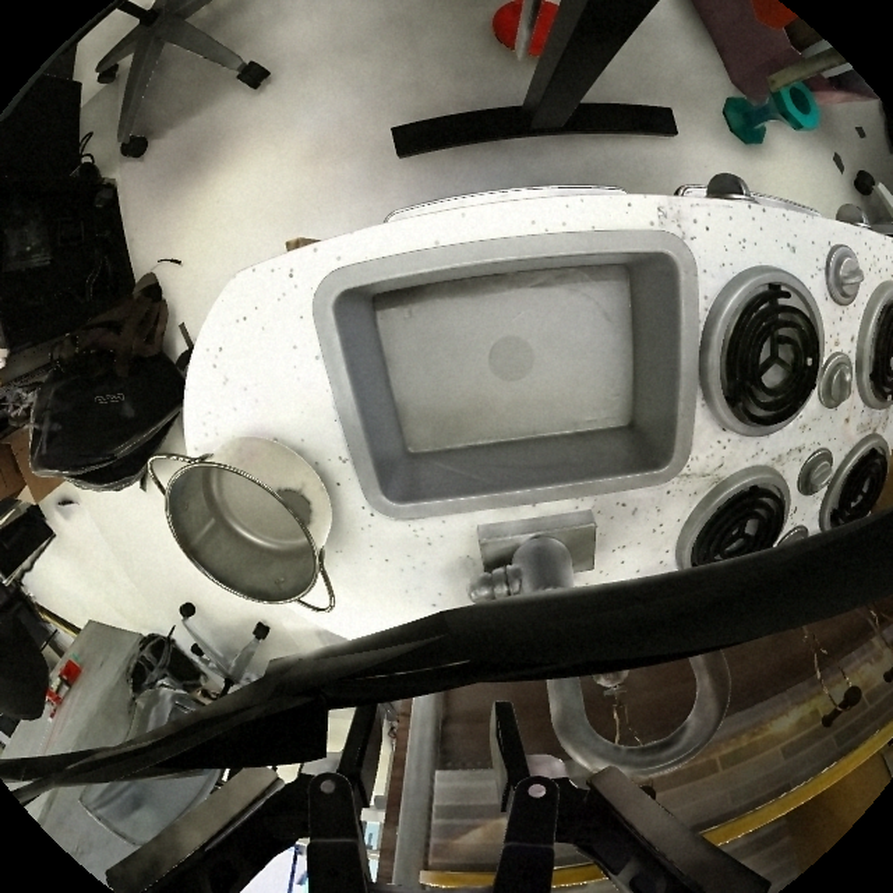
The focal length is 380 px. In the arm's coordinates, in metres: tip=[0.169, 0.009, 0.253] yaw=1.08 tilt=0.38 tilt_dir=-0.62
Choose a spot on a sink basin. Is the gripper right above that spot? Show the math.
Sink basin: at (509, 408)
Going straight down, the gripper lands at: (457, 435)
Error right in the image ≈ 0.044 m
Error up in the image ≈ 0.027 m
Image right, in the arm's axes = (cos(yaw), sin(yaw)) = (cos(1.08), sin(1.08)) = (0.471, 0.882)
Image up, in the arm's axes = (-sin(yaw), cos(yaw)) = (-0.882, 0.471)
Move = error right · image right + error up · image up = 0.044 · (0.471, 0.882) + 0.027 · (-0.882, 0.471) = (-0.003, 0.052) m
New position = tip + move = (0.169, 0.009) + (-0.003, 0.052) = (0.166, 0.061) m
Distance to move = √((-0.003)² + 0.052²) = 0.052 m
Lined up (within 0.02 m)? 0.052 ≥ 0.02, so no
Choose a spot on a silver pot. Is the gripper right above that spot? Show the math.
Silver pot: at (264, 547)
Going straight down, the gripper lands at: (457, 435)
Error right in the image ≈ -0.171 m
Error up in the image ≈ -0.081 m
Image right, in the arm's axes = (cos(yaw), sin(yaw)) = (cos(1.08), sin(1.08)) = (0.471, 0.882)
Image up, in the arm's axes = (-sin(yaw), cos(yaw)) = (-0.882, 0.471)
Move = error right · image right + error up · image up = -0.171 · (0.471, 0.882) + (-0.081) · (-0.882, 0.471) = (-0.009, -0.189) m
New position = tip + move = (0.169, 0.009) + (-0.009, -0.189) = (0.160, -0.180) m
Distance to move = √((-0.009)² + (-0.189)²) = 0.189 m
Lined up (within 0.02 m)? 0.189 ≥ 0.02, so no
